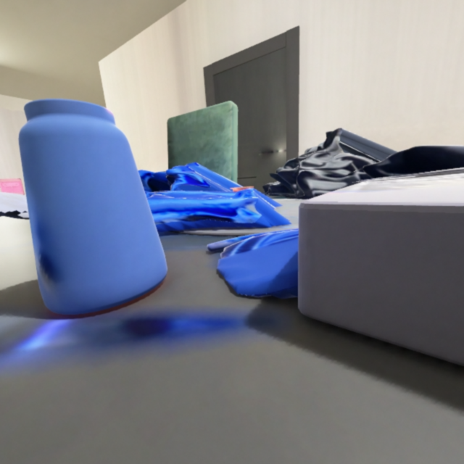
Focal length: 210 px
Q: Give an estimate of the overall length of the blue tapered cylinder.
[a] 83 millimetres
[b] 159 millimetres
A: a
Q: The blue tapered cylinder — depth?
[a] 80 millimetres
[b] 42 millimetres
A: a
